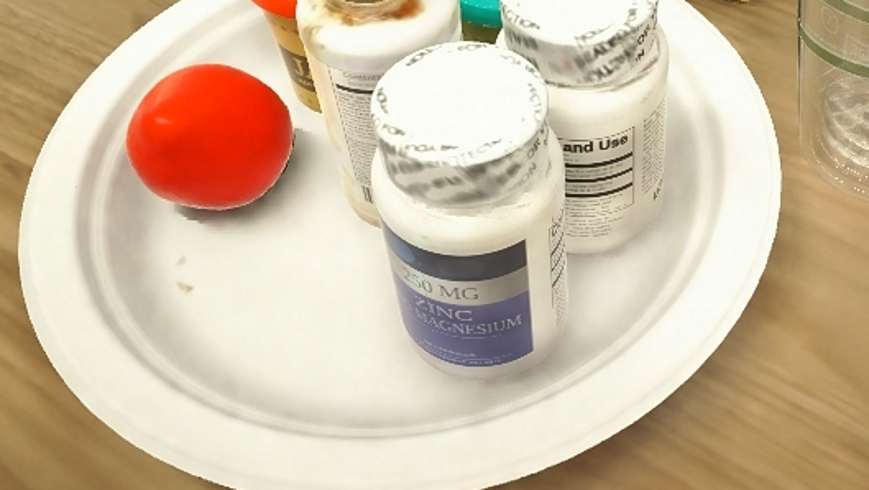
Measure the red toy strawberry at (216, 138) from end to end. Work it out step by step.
Physical span ≈ 4.6 cm
Edges: (133, 113), (289, 160)
Span in the image = sqrt((289 - 133)^2 + (160 - 113)^2) = 163 px
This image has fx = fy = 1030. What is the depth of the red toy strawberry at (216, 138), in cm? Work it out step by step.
Depth = focal length * physical span / span in the image = 1030 * 4.6 / 163 = 29.1 cm
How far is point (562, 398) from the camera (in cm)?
24.9
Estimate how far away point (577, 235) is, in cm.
29.4
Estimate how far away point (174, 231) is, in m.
0.310
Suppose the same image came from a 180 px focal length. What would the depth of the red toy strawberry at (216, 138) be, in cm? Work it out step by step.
Depth = focal length * physical span / span in the image = 180 * 4.6 / 163 = 5.1 cm
